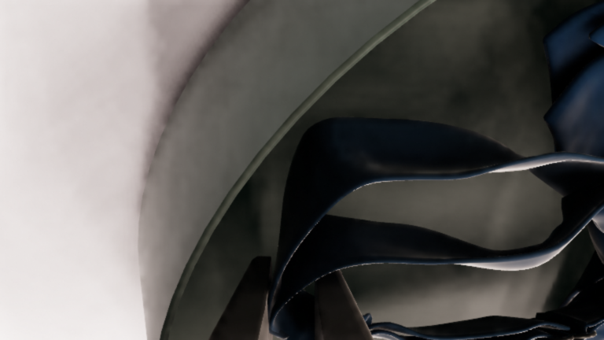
> Roughly how far is the spot at (270, 138) from the spot at (413, 227) in the actual scene? Round it.
2 inches
> What distance separates the spot at (369, 97) from the camera? Round it.
4 inches
> Give the depth of the spot at (413, 227) relative to the camera. Round it.
4 inches
> Report the depth value at the spot at (392, 138). Round it.
4 inches
> Estimate depth: the spot at (429, 169). Round it.
4 inches
> camera to the spot at (481, 312) distance pls
Round it.
6 inches
> Measure how far the spot at (369, 97) and the spot at (481, 312) are from each other. Round it.
3 inches
